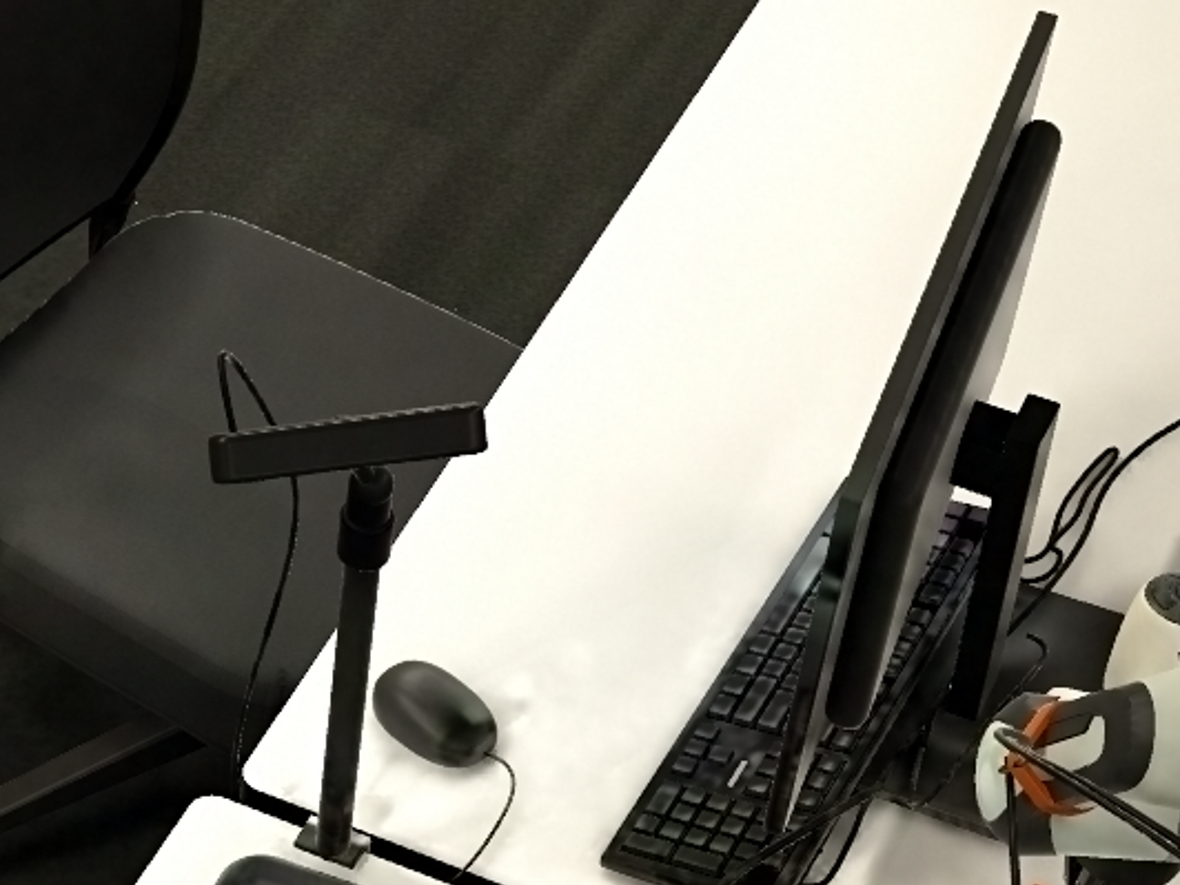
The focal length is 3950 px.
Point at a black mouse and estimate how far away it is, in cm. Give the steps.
Location: (433, 708)
Opposite edges: (410, 751), (459, 679)
Size in the image = sqrt((459 - 410)^2 + (751 - 679)^2) = 87 px
True size ≈ 6.4 cm
Depth = focal length * true size / size in the image = 3950 * 6.4 / 87 = 290.6 cm
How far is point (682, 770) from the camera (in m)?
2.837
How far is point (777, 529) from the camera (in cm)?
304.0
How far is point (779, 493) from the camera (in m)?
3.068
